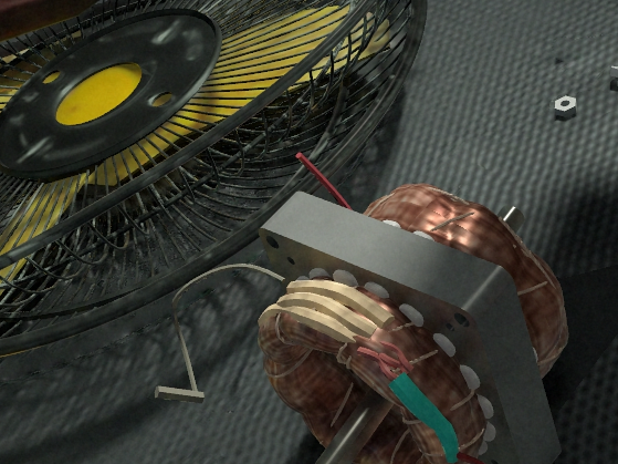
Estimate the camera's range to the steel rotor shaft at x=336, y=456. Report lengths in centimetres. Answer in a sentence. It's roughly 40.6 cm from the lens.
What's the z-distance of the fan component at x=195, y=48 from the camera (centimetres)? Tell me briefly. 59.1 cm from the camera.
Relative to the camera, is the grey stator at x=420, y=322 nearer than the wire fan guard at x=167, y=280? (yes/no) yes
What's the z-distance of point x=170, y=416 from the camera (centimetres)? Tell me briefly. Approximately 49.5 cm.
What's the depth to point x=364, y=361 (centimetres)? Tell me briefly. 39.1 cm, roughly.
